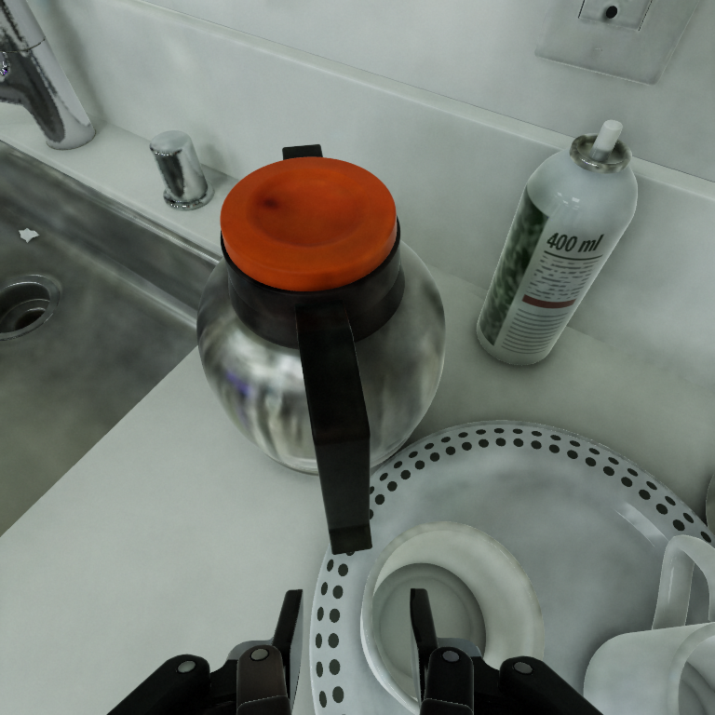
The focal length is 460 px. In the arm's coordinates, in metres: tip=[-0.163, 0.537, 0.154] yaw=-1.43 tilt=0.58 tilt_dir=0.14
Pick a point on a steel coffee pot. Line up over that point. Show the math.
Steel coffee pot: at (296, 368)
Going straight down, the gripper lands at: (357, 626)
Offset right in the picture ≈ -0.031 m
Offset up in the picture ≈ 0.111 m
Picture right, in the arm's axes = (cos(yaw), sin(yaw)) = (cos(-1.43), sin(-1.43)) = (0.140, -0.990)
Picture up, in the arm's axes = (-sin(yaw), cos(yaw)) = (0.990, 0.140)
Move = offset right · picture right + offset up · picture up = -0.031 · (0.140, -0.990) + 0.111 · (0.990, 0.140) = (0.106, 0.046) m
Target = tip + move = (-0.163, 0.537) + (0.106, 0.046) = (-0.057, 0.583) m
Distance to move = √(0.106² + 0.046²) = 0.116 m
Already lined up (within 0.02 m)? 0.116 ≥ 0.02, so no
